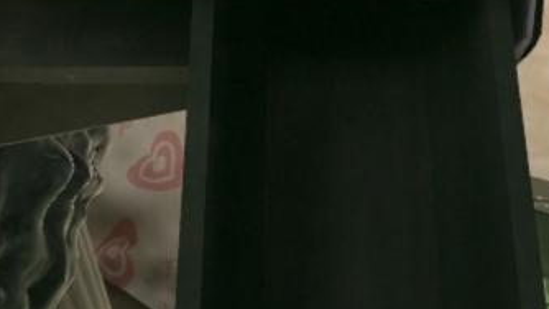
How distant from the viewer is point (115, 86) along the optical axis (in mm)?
82

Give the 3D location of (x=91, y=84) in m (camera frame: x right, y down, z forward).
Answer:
(-0.017, -0.006, 0.082)

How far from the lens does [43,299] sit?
212 millimetres

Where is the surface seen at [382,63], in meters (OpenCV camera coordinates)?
(0.009, -0.008, 0.073)

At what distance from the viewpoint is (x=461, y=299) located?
0.209ft

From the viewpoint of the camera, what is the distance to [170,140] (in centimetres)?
45.1

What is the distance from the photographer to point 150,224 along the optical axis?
448 millimetres

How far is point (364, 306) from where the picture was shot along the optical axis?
2.57 inches

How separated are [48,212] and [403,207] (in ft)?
0.50

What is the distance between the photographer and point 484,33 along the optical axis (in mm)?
64

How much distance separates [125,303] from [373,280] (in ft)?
1.32

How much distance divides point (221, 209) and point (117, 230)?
401 millimetres

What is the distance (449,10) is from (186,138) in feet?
0.09

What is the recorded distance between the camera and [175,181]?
0.45 meters

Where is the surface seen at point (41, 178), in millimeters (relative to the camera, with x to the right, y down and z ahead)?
(-50, 5, 194)

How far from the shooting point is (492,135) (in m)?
0.06
